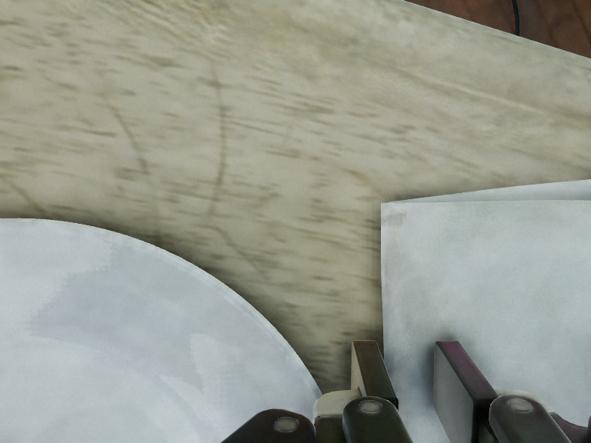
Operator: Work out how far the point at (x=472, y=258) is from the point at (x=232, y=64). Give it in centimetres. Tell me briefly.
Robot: The 3D distance between the point at (x=472, y=258) and the point at (x=232, y=64) comes to 8.4 centimeters.
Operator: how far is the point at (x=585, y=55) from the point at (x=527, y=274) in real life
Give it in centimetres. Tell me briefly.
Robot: The distance from the point at (x=527, y=274) to the point at (x=585, y=55) is 104.4 centimeters.
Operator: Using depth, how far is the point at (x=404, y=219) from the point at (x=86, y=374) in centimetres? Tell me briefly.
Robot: Going straight from the point at (x=404, y=219) to the point at (x=86, y=374) covers 10.1 centimeters.
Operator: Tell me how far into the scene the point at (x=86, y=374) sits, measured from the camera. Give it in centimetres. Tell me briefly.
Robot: From the lens, the point at (x=86, y=374) is about 16.5 centimeters away.
